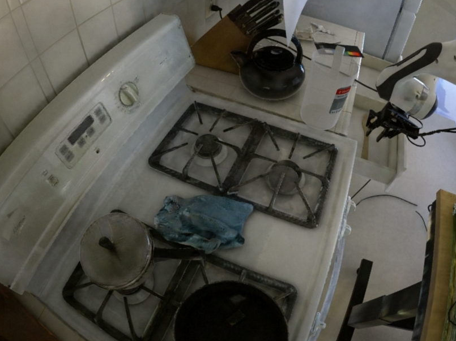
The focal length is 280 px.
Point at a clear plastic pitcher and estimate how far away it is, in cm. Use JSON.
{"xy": [327, 64], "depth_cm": 76.6}
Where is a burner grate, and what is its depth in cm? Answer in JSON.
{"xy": [324, 187], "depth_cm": 67.1}
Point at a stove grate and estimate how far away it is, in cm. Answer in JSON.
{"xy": [240, 155], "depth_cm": 71.6}
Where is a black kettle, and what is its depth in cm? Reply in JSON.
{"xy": [259, 76], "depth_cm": 80.6}
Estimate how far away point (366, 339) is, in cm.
111.5
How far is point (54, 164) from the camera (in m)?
0.409
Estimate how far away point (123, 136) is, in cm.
56.3
